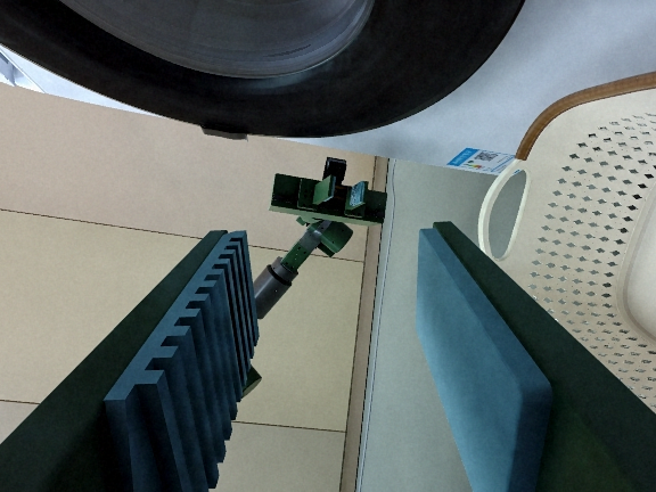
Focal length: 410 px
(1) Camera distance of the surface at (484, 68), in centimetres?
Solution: 38.6 centimetres
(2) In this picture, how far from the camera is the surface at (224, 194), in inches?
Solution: 59.3 inches
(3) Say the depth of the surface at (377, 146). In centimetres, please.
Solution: 58.5 centimetres
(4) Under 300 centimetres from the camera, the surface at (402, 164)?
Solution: Yep
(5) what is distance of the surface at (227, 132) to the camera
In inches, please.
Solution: 20.3 inches
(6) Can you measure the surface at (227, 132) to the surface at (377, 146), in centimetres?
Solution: 20.9 centimetres
